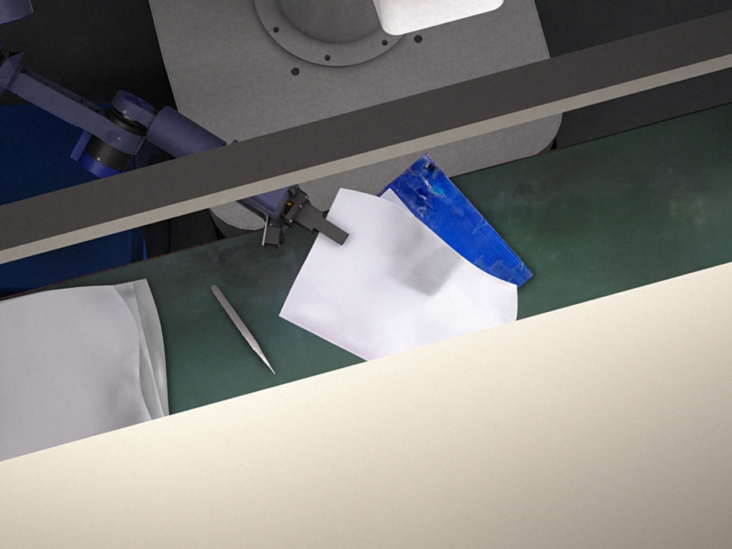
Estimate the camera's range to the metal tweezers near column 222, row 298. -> About 2.18 m.
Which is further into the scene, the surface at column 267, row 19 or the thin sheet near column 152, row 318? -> The surface at column 267, row 19 is the farther one.
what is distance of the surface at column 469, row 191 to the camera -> The surface at column 469, row 191 sits about 2.20 m away.
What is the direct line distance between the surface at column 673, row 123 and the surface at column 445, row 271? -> Estimated: 0.40 m.
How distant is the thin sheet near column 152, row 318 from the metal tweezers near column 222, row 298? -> Close to 0.09 m.
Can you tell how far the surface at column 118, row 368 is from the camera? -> Somewhere near 2.15 m.
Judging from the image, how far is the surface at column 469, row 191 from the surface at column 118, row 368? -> My estimate is 0.49 m.
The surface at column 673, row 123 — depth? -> The depth is 2.22 m.
